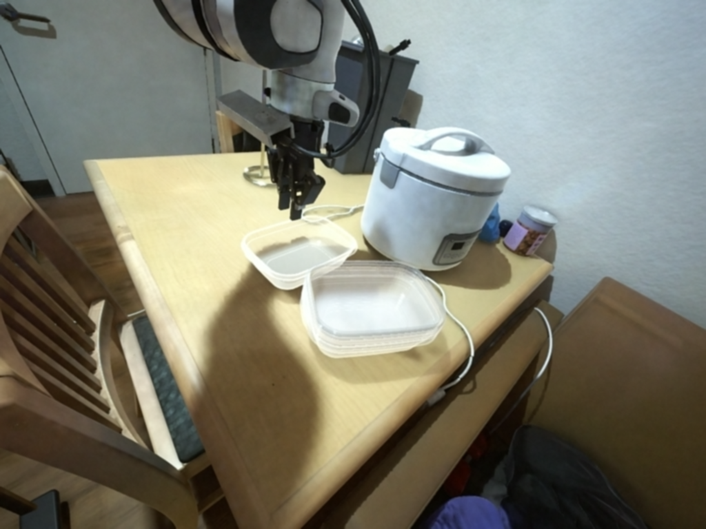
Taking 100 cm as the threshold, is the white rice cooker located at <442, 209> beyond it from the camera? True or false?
false
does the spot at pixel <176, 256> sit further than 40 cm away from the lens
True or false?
true
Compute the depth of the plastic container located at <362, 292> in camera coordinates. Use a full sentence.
The z-distance from the camera to the plastic container located at <362, 292> is 49.3 cm.
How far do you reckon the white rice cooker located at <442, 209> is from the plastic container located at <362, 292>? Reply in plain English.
Straight-line distance, the white rice cooker located at <442, 209> to the plastic container located at <362, 292>: 20.5 cm.
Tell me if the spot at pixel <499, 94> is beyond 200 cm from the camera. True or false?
false
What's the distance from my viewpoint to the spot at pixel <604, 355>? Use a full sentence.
The camera sees the spot at pixel <604, 355> at a depth of 58.0 cm.
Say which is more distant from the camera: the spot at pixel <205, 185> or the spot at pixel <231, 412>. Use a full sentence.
Of the spot at pixel <205, 185> and the spot at pixel <231, 412>, the one with the larger depth is the spot at pixel <205, 185>.
